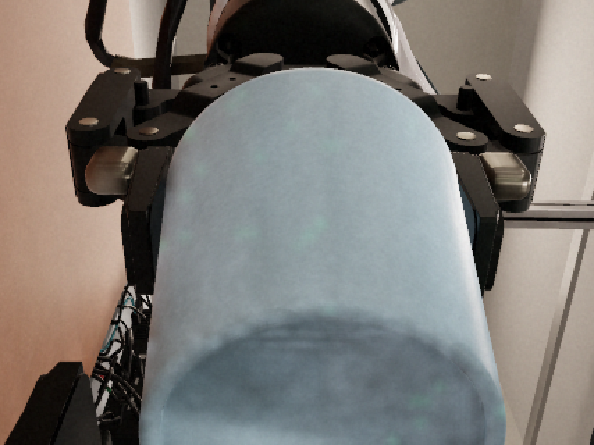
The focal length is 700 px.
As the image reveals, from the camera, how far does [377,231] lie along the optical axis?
0.369 feet

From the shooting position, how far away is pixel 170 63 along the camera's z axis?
0.968 ft

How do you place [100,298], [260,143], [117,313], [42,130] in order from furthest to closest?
[117,313] → [100,298] → [42,130] → [260,143]

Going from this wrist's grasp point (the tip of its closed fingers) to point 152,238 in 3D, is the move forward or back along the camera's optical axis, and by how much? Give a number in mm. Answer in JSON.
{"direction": "forward", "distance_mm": 27}

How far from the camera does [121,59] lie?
299 millimetres

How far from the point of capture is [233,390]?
0.358ft

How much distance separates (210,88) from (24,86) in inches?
19.98

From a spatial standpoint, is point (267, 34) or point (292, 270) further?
point (267, 34)

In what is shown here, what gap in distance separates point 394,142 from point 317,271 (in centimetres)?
4.8

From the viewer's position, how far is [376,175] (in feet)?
0.416

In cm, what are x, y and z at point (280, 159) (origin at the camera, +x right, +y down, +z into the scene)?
(-0.3, -1.2, 13.0)

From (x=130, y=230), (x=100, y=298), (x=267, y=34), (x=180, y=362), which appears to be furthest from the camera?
(x=100, y=298)

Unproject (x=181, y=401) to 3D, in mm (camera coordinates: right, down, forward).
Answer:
(-18, 28, 110)

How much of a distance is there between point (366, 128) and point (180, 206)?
0.041m

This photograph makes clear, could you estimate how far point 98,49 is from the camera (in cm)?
29.4

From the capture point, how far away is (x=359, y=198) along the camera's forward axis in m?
0.119

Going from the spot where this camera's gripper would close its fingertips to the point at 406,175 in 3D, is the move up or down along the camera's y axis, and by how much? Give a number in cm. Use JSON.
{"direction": "up", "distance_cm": 3.5}

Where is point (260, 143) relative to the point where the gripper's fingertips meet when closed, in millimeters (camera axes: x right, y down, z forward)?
(-16, -41, 4)

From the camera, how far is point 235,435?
0.374ft

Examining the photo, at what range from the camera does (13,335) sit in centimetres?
63.7

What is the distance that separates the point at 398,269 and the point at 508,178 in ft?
0.281

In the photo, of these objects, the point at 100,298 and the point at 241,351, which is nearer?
the point at 241,351

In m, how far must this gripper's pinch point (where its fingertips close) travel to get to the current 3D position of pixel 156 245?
0.057

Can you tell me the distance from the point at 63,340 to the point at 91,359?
4.85 inches

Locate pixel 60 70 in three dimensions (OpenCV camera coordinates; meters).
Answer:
(-0.257, -0.166, 0.762)

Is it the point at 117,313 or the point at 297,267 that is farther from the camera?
the point at 117,313

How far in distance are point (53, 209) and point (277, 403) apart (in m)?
0.684
